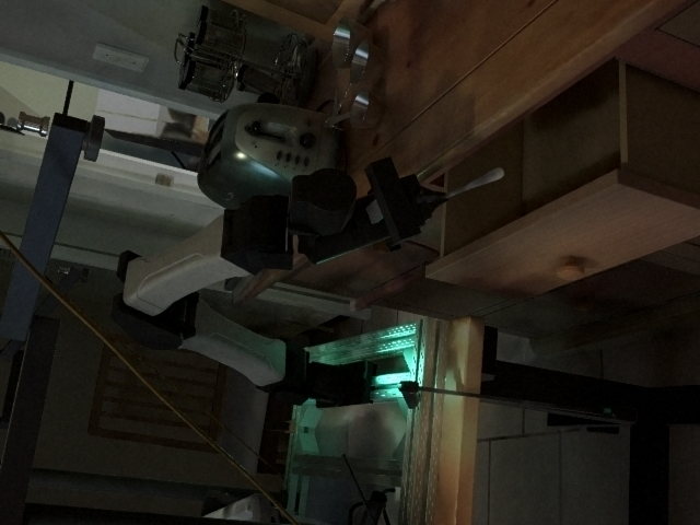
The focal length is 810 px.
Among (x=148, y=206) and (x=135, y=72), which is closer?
(x=135, y=72)

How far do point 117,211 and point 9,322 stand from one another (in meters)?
2.00

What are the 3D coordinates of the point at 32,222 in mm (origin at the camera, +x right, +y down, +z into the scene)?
(-260, -33, 662)

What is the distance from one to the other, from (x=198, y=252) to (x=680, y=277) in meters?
0.98

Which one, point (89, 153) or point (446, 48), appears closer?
point (89, 153)

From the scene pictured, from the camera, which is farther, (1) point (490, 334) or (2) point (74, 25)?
(2) point (74, 25)

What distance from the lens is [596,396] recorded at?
154.3 cm

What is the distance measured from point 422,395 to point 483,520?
128.9 cm

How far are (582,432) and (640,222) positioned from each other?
3.804 feet

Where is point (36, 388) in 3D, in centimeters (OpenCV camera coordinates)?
(-28.1, 11.3, 72.5)

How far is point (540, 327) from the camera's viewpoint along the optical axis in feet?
6.37

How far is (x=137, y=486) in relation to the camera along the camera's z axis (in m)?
1.39

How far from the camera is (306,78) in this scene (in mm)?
1584

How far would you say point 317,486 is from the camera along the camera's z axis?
1.48m

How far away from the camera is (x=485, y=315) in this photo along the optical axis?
1886 mm

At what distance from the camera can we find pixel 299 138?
131.8 cm

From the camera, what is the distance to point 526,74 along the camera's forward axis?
86.2 centimetres

